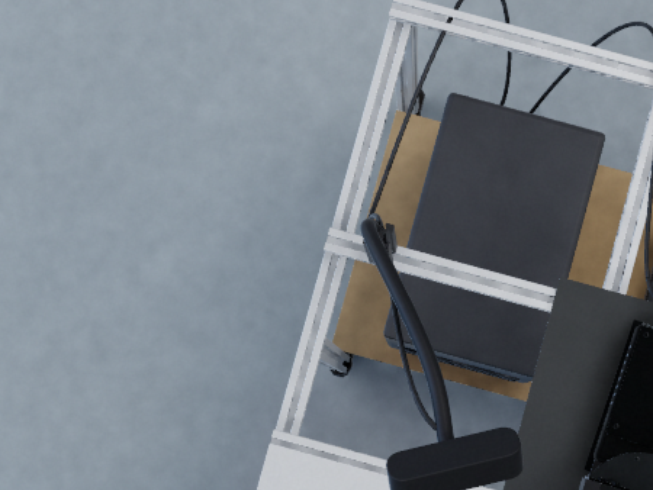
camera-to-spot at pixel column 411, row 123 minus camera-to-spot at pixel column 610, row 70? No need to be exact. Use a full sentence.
The spot at pixel column 411, row 123 sits 58 centimetres further back.
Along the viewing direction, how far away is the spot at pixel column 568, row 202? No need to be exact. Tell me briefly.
Its depth is about 214 centimetres.
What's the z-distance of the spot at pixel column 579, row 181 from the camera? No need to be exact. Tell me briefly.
Looks like 214 centimetres.
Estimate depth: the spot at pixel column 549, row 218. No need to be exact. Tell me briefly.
It's roughly 214 centimetres from the lens.
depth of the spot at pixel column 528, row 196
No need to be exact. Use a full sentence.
The camera is 214 centimetres from the spot at pixel column 528, row 196.
